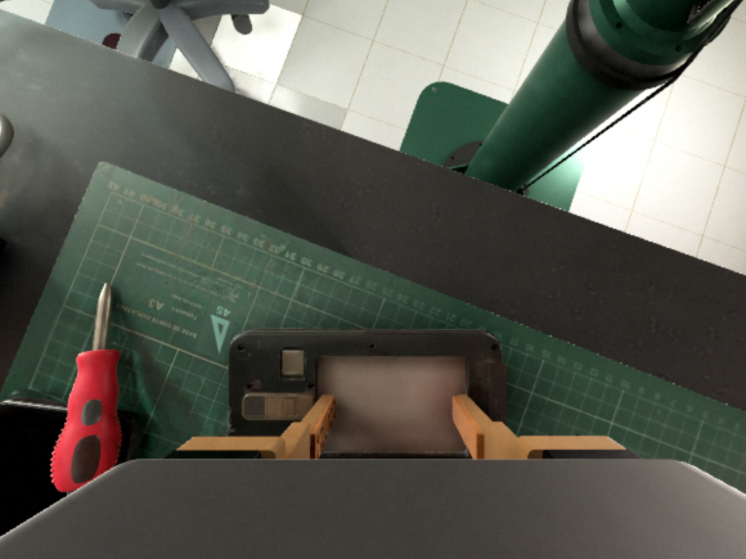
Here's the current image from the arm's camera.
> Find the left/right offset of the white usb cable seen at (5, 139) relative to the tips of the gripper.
left: 8.5 in
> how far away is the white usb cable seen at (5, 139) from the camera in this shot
5.4 in
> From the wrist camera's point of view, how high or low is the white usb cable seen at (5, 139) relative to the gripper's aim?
up: 5.7 in
